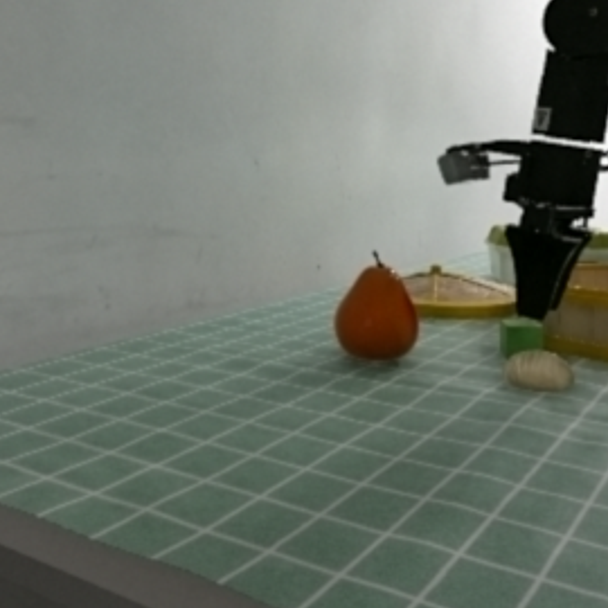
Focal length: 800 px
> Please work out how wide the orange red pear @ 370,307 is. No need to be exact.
8 cm
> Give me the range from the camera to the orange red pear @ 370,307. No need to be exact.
71 cm
